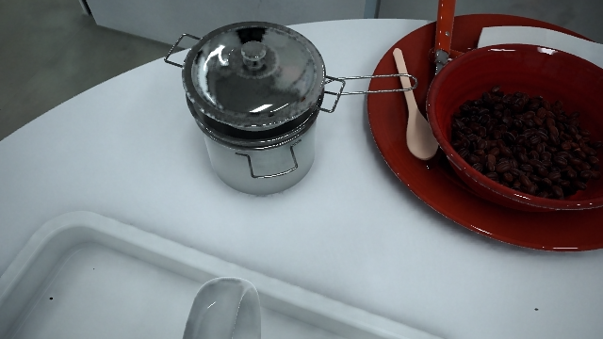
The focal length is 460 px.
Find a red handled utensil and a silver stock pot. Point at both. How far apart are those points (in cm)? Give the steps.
Red handled utensil: at (448, 13), depth ≈ 44.4 cm
Silver stock pot: at (275, 166), depth ≈ 34.6 cm
Gap in the image plane ≈ 21.7 cm
Depth gap = 44.4 − 34.6 = 9.8 cm
Straight-line distance = √(gap in the image plane² + depth gap²) = √(21.7² + 9.8²) = 23.8 cm
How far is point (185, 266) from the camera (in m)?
0.32
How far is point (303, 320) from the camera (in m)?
0.31
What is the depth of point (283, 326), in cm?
31.6
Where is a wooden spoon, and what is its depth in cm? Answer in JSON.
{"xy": [419, 126], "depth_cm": 38.8}
